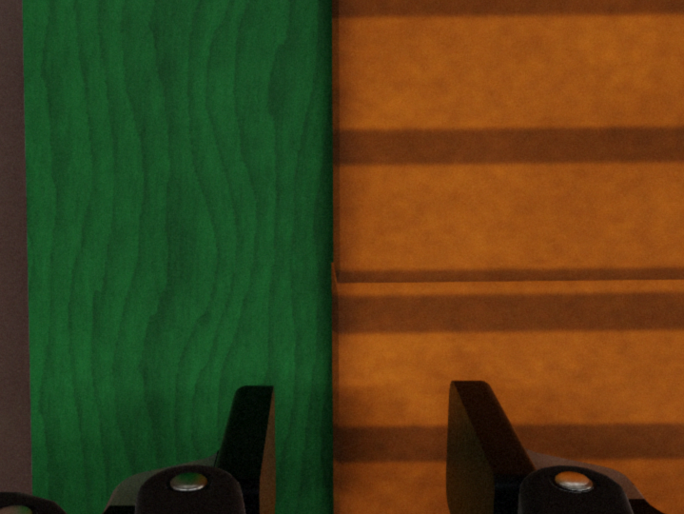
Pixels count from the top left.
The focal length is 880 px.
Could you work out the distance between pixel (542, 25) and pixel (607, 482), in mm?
88 mm
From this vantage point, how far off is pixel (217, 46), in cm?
16.0 cm
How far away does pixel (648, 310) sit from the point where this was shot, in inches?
6.5 in
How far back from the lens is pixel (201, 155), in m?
0.163 m
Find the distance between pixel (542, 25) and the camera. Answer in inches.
6.2 in
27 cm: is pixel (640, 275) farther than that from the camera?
No
